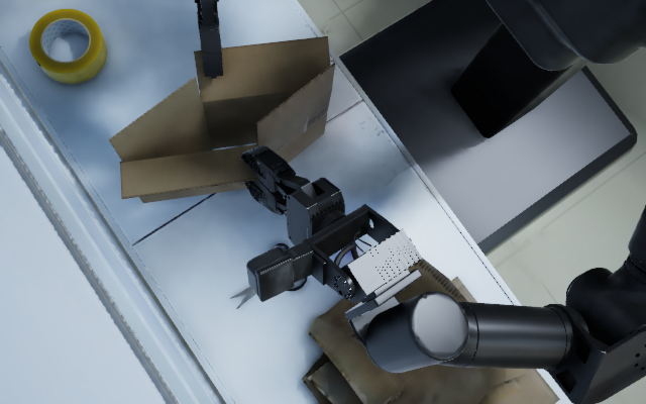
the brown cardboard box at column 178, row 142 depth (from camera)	99 centimetres.
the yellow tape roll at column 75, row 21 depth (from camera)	111 centimetres.
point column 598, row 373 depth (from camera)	74 centimetres.
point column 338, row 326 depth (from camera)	106 centimetres.
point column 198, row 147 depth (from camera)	105 centimetres.
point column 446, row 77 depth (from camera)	152 centimetres.
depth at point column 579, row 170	150 centimetres.
